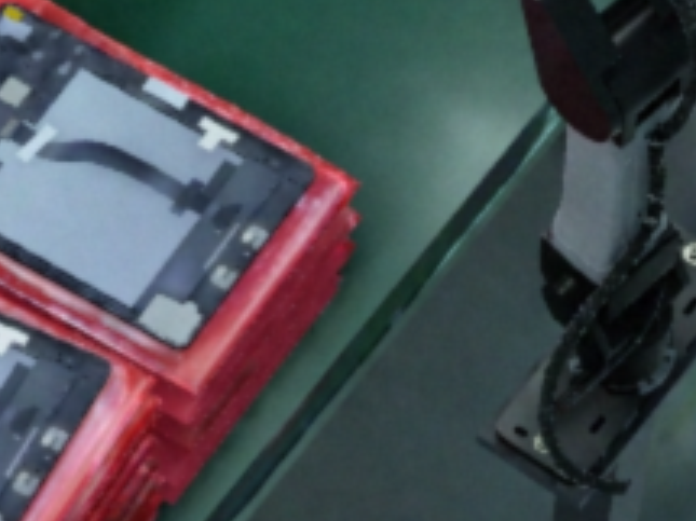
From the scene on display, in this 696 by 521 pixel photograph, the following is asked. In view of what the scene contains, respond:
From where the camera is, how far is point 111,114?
13.980ft

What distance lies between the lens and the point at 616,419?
425.5 cm

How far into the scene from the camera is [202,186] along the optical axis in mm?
4230

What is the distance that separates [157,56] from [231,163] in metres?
0.174

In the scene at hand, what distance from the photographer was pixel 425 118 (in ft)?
14.337

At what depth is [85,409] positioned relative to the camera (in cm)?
408.1

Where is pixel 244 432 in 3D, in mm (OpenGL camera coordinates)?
(-69, -114, -4258)

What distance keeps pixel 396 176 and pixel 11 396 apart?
387 millimetres

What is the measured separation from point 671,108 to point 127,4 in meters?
0.542

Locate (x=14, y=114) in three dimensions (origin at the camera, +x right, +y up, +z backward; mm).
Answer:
(-222, 97, -4261)

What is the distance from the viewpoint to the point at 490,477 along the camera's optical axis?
16.601ft

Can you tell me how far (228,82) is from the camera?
4.378m

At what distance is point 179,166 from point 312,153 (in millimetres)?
91

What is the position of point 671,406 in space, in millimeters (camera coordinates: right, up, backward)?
(258, -116, -5093)

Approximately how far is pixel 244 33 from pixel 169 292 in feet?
0.903

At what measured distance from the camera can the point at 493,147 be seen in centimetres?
436.1

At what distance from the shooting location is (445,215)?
433.7 centimetres
